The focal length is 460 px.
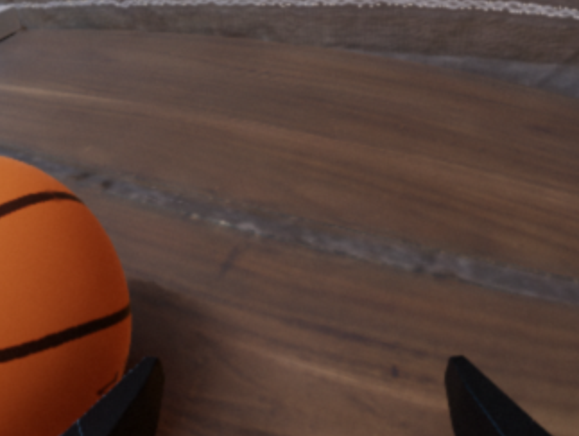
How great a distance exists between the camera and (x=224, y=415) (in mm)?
176

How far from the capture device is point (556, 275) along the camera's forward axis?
0.222 meters

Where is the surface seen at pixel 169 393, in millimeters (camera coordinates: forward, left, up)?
(183, 52, -76)

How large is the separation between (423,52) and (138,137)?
0.287 m

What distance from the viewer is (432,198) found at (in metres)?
0.273

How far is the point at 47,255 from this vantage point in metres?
0.118

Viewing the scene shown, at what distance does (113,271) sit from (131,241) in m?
0.112

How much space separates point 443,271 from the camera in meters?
0.229

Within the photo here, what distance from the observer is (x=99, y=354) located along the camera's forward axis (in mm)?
128

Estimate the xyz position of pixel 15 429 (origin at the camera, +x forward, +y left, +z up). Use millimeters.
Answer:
(106, 79, -62)

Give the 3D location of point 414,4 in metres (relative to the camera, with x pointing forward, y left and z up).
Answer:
(0.395, -0.121, 0.205)

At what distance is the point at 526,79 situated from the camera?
39.8 centimetres

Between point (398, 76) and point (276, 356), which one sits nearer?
point (276, 356)

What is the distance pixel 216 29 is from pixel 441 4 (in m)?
0.253

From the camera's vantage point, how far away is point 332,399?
0.181 metres

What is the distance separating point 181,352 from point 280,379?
47 millimetres

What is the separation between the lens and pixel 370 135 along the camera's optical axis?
0.327m

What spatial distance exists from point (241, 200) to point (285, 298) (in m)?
0.080

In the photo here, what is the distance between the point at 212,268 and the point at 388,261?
9.3 centimetres
